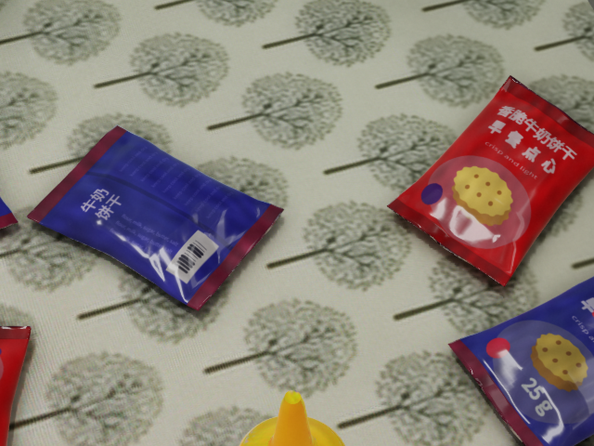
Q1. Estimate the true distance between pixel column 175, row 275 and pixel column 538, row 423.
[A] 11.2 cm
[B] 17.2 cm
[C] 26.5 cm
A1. [B]

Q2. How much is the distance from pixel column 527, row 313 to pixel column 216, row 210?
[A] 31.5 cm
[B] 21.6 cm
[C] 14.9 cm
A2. [C]

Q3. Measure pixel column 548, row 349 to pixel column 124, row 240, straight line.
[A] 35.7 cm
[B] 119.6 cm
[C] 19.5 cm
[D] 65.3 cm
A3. [C]

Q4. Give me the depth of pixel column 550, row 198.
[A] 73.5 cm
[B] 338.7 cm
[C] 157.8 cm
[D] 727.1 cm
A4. [A]

